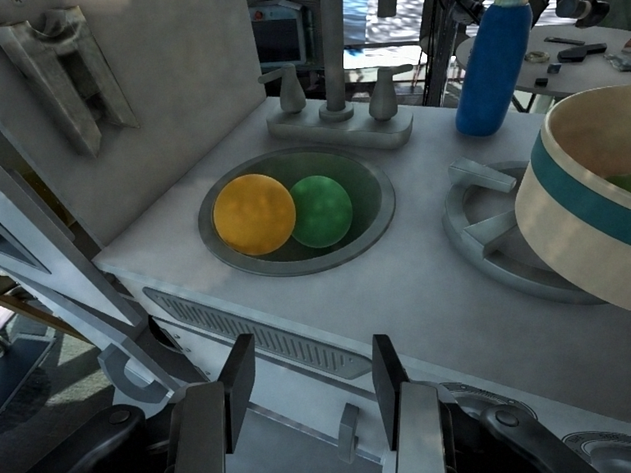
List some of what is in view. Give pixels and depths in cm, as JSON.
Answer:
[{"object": "blue bottle", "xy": [502, 29], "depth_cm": 25.6}]

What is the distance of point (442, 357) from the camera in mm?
171

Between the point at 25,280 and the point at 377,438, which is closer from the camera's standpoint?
the point at 377,438

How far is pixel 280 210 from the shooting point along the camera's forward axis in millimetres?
242

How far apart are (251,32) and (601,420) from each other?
446 millimetres

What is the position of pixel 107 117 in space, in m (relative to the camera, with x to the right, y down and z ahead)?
(-0.150, -0.086, 0.232)

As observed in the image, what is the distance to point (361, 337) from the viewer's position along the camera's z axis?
7.20 inches

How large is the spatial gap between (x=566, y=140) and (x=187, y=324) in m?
0.318

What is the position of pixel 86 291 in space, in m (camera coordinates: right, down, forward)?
(-0.205, 0.050, 0.288)

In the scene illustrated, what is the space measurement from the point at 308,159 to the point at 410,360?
0.221 meters

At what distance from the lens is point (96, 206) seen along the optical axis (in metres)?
0.243

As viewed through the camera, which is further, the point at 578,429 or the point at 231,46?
the point at 231,46

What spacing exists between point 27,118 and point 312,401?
30.7cm

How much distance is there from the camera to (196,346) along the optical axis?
1.085 feet

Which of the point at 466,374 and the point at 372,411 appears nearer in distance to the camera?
the point at 466,374

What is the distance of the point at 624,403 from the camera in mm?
148

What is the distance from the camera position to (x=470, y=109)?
0.972 ft

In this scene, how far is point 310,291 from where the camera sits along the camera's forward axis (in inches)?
8.21
